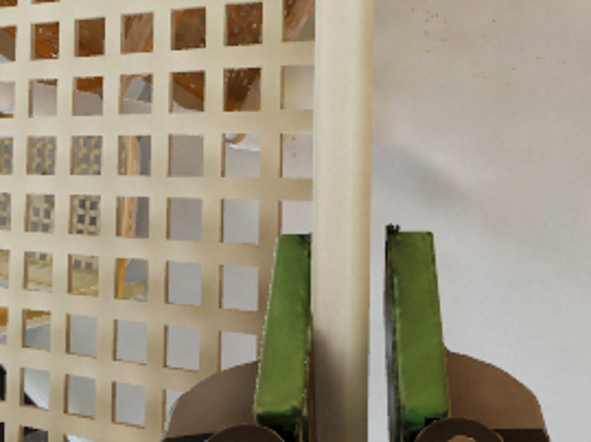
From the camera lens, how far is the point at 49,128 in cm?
17.4

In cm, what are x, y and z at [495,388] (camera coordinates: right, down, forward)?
(2.7, 2.2, 9.1)

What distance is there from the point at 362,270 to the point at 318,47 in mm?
33

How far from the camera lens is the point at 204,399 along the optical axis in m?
0.095

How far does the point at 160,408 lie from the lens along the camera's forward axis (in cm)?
16.1

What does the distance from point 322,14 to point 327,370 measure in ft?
0.168

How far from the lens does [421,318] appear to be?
98mm

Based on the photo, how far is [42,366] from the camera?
17.7cm

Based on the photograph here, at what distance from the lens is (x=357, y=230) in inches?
3.82

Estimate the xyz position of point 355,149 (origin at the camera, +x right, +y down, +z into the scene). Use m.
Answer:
(0.009, -0.010, 0.096)

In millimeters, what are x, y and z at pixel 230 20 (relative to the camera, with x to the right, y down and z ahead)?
(-53, -170, 572)

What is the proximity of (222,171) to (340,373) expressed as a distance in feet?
0.216

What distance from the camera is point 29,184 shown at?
177 millimetres

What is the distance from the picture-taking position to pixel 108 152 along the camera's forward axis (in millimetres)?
165

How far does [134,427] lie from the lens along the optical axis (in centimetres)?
16.5
